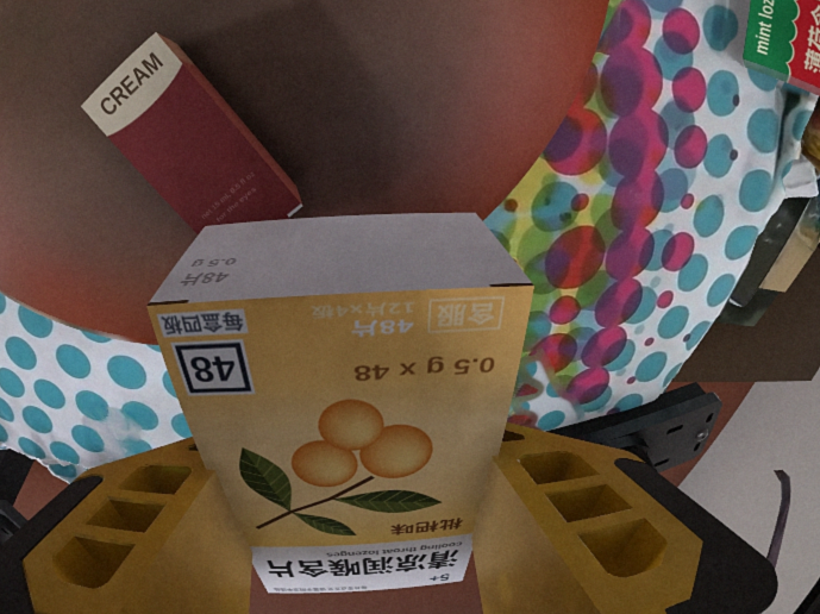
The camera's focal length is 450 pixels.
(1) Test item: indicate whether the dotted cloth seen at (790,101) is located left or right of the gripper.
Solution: right
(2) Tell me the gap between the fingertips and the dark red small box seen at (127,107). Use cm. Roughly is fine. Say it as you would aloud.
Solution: ten centimetres
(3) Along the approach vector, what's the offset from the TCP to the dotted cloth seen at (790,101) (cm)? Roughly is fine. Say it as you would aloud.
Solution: ten centimetres
